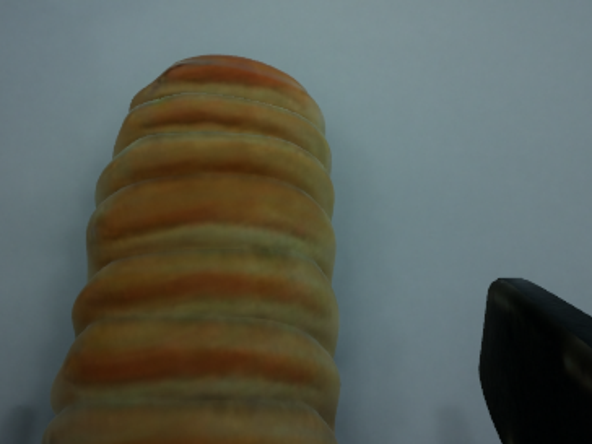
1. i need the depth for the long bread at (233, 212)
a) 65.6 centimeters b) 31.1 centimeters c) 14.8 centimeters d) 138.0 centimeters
c
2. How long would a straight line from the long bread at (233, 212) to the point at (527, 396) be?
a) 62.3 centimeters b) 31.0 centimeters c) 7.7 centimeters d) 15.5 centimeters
c
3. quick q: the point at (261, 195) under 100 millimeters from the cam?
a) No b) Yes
a
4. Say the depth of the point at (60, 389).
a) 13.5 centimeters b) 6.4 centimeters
a
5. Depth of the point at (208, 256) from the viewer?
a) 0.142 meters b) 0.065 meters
a
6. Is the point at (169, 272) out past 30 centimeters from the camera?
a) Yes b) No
b
